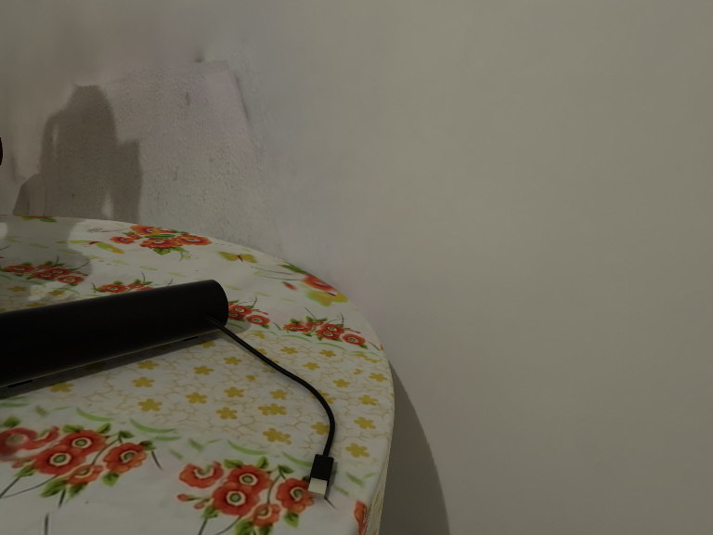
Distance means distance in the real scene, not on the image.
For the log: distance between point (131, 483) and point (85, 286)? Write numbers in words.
three hundred forty-eight millimetres
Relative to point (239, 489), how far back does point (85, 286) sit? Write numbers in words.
two hundred forty-nine millimetres
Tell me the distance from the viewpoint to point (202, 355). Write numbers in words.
four hundred forty-three millimetres
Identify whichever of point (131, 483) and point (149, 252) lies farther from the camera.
point (149, 252)
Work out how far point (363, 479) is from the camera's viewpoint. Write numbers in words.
three hundred twenty-two millimetres
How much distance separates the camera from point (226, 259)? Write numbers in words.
seven hundred thirty-four millimetres
